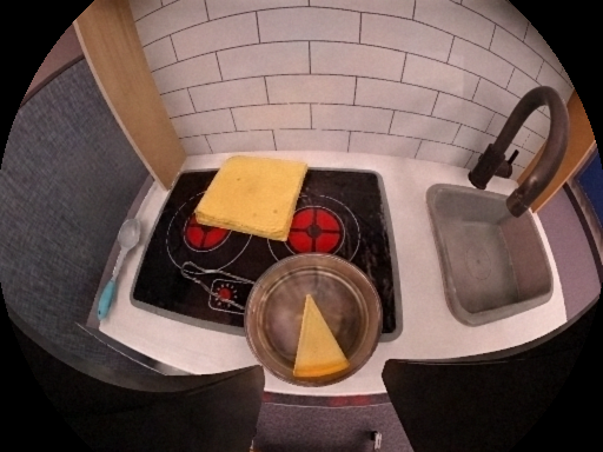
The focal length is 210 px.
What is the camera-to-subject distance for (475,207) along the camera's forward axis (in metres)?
0.25

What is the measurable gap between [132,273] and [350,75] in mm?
329

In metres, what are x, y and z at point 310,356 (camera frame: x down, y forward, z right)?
(0.081, 0.114, 0.005)

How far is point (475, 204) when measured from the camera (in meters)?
0.24

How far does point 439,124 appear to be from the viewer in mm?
208

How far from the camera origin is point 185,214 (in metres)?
0.22

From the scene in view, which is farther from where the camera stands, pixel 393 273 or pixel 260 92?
pixel 260 92

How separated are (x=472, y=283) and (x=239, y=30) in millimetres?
423

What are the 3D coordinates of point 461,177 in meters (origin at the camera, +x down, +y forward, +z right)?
(-0.073, 0.248, 0.240)

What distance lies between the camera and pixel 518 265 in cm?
21.5

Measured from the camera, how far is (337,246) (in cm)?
19.5

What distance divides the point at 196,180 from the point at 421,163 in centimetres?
31.3

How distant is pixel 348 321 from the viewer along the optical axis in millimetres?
156

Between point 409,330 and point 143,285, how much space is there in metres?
0.27

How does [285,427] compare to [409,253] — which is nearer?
[409,253]

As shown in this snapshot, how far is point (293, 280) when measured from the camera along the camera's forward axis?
174 mm

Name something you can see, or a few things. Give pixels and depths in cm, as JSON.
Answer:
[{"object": "spoon", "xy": [132, 233], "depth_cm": 21.0}, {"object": "cheese", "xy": [324, 347], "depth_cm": 11.6}, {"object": "tap spout", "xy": [516, 203], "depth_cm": 11.9}, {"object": "yellow folded cloth", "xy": [249, 186], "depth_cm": 22.9}]

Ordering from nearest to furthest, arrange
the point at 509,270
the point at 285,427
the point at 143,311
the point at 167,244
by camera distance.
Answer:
the point at 143,311 → the point at 167,244 → the point at 509,270 → the point at 285,427
